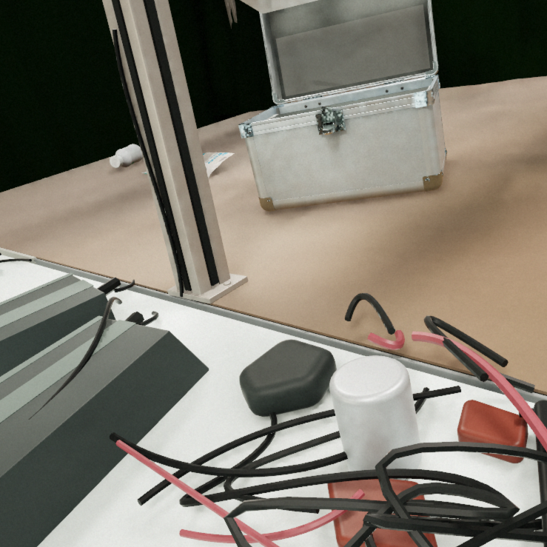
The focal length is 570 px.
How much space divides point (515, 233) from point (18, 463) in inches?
17.39

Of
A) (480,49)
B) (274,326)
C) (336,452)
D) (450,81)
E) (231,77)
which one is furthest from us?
(231,77)

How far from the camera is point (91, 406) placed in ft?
1.126

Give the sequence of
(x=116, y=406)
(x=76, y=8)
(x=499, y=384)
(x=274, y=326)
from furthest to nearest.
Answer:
1. (x=76, y=8)
2. (x=274, y=326)
3. (x=116, y=406)
4. (x=499, y=384)

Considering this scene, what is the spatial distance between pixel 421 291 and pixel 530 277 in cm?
8.4

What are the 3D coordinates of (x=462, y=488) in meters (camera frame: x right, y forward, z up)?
(0.067, 0.199, -0.076)

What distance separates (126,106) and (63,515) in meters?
1.932

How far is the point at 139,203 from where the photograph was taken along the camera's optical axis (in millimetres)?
1027

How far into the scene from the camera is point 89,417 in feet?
1.118

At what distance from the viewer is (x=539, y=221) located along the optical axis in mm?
534

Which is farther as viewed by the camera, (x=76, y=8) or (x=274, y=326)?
(x=76, y=8)

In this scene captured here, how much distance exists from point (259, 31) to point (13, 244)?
1.339 meters

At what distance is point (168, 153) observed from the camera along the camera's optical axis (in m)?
0.500

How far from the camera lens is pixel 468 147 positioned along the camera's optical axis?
86.5 cm

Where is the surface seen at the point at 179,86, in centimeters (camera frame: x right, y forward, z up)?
(-8.3, 50.1, 16.4)

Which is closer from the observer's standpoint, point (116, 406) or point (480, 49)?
point (116, 406)

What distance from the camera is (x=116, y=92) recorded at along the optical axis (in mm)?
2026

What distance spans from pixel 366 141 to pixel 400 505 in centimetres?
56.3

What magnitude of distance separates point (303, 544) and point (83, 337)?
24.0cm

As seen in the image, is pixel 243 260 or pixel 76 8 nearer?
pixel 243 260

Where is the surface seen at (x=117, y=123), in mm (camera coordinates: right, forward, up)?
(-557, 2045, 535)

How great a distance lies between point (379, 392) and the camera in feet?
0.865

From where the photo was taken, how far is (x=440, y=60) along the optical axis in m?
1.514
